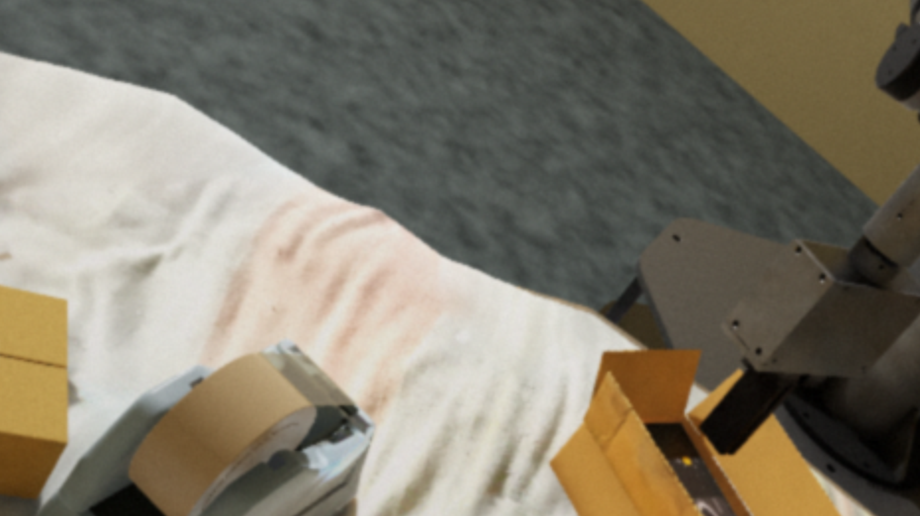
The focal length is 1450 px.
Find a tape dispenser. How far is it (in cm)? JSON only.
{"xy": [232, 422], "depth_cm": 80.7}
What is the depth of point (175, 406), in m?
0.807
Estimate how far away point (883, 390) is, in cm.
164.2
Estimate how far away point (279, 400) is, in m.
0.828
